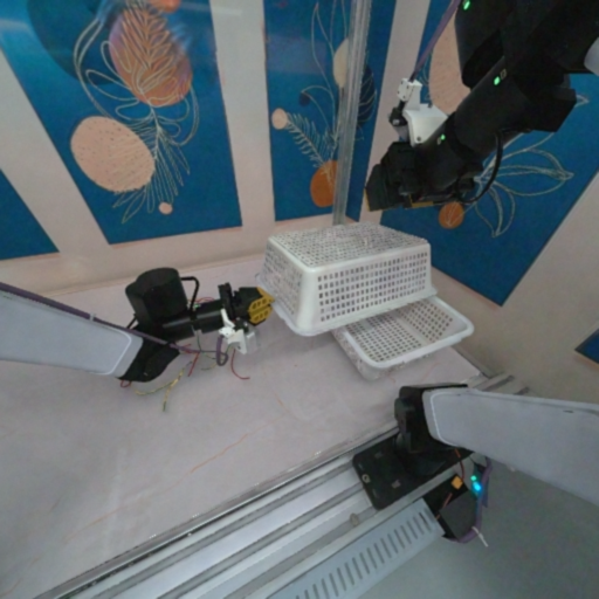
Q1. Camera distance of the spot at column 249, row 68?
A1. 608 mm

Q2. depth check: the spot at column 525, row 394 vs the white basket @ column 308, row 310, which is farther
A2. the spot at column 525, row 394

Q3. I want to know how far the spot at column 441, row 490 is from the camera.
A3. 377 mm

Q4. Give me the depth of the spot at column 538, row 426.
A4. 161 mm

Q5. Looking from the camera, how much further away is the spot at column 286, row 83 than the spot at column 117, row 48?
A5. 146 mm

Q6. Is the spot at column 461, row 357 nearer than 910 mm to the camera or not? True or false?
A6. true

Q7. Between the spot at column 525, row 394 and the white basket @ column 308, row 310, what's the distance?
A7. 486 mm

